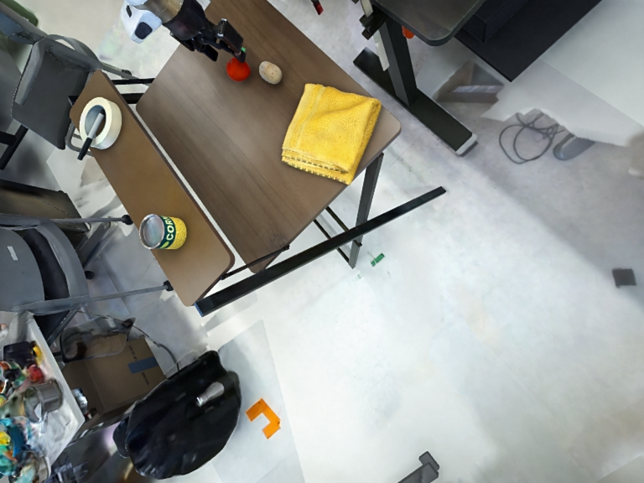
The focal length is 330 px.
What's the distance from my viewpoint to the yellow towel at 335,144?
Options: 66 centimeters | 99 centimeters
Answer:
66 centimeters
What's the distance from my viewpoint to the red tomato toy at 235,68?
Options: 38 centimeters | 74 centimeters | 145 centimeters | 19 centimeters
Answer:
74 centimeters
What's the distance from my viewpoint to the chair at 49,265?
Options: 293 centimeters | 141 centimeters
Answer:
141 centimeters
